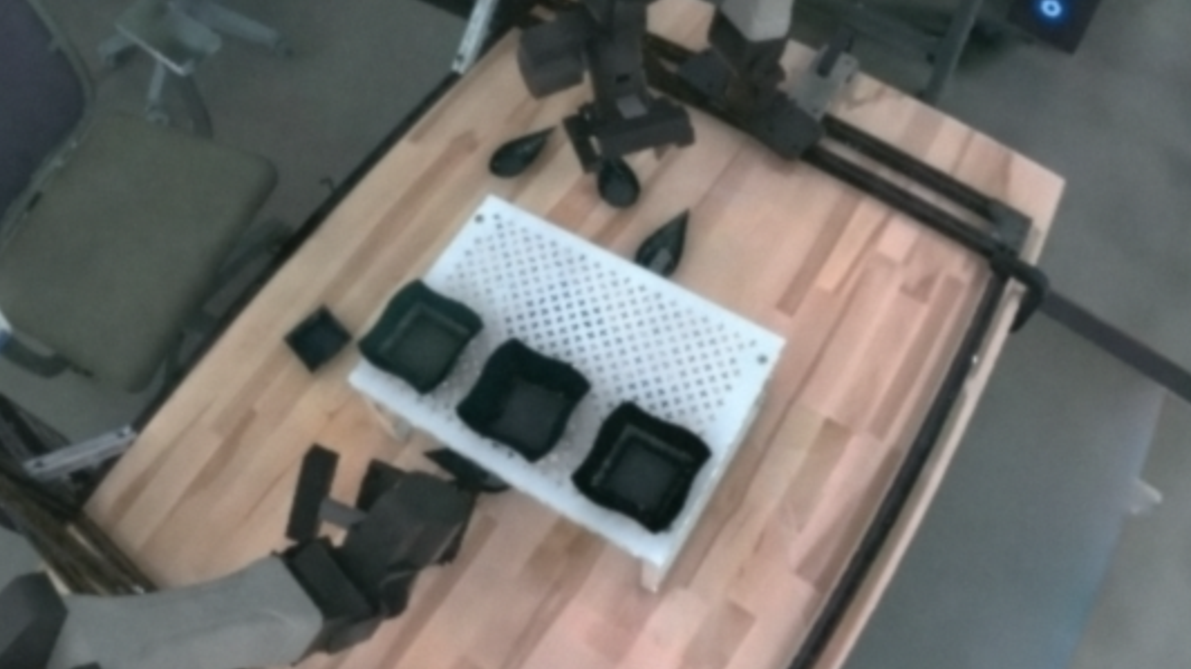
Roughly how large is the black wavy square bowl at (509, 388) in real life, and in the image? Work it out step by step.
Real size ≈ 8.3 cm
Opposite edges: (497, 441), (549, 355)
Apparent size = √((549 − 497)² + (441 − 355)²) = 100 px
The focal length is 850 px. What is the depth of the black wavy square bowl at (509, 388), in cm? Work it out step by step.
Depth = focal length × real size / apparent size = 850 × 8.3 / 100 = 70.6 cm
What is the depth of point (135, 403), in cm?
181.0
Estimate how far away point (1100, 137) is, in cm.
209.9
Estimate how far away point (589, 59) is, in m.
0.830
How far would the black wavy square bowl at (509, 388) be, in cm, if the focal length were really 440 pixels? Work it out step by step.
Depth = focal length × real size / apparent size = 440 × 8.3 / 100 = 36.5 cm
